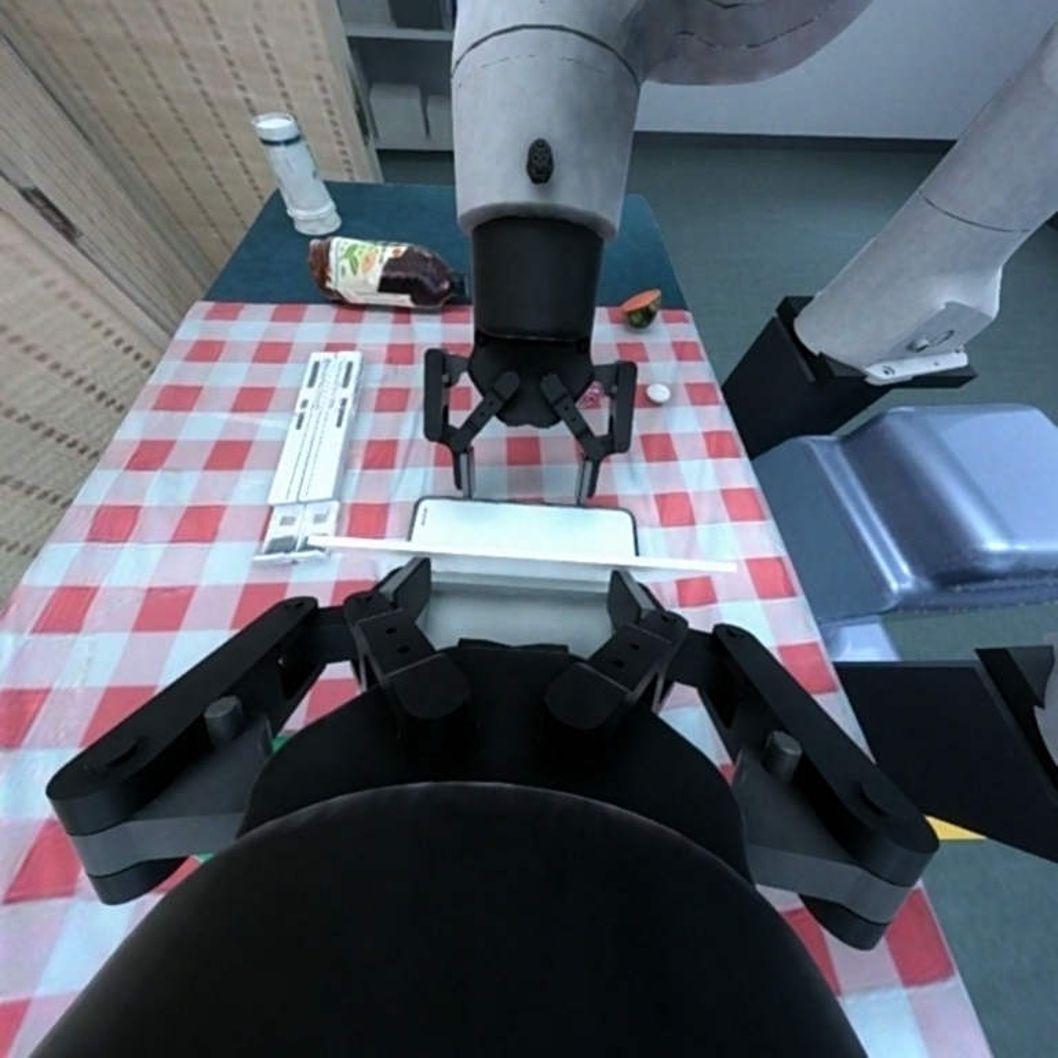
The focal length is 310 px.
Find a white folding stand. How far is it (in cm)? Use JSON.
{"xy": [307, 500], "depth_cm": 30.7}
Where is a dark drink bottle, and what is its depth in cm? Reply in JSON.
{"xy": [346, 276], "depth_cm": 40.1}
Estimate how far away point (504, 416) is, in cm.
21.3
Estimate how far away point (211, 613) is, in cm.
27.1
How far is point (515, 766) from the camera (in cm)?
5.3
